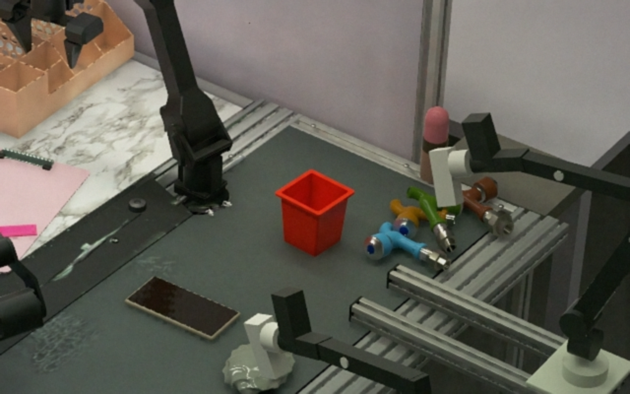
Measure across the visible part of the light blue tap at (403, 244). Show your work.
True size ≈ 12.4 cm
Edges: (366, 238), (444, 252)
Size in the image = √((444 − 366)² + (252 − 238)²) = 79 px
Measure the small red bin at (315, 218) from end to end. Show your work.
True size ≈ 11.9 cm
Edges: (293, 245), (327, 177)
Size in the image = √((327 − 293)² + (245 − 177)²) = 76 px
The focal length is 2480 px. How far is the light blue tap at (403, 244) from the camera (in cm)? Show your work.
Depth = focal length × true size ÷ size in the image = 2480 × 12.4 ÷ 79 = 389.3 cm
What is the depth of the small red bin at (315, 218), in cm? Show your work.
Depth = focal length × true size ÷ size in the image = 2480 × 11.9 ÷ 76 = 388.3 cm
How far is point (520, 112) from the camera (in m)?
4.274
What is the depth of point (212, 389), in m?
3.596
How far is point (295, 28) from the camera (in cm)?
413.1
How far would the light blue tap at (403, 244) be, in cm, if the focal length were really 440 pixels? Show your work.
Depth = focal length × true size ÷ size in the image = 440 × 12.4 ÷ 79 = 69.1 cm
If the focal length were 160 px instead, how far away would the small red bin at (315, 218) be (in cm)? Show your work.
Depth = focal length × true size ÷ size in the image = 160 × 11.9 ÷ 76 = 25.1 cm
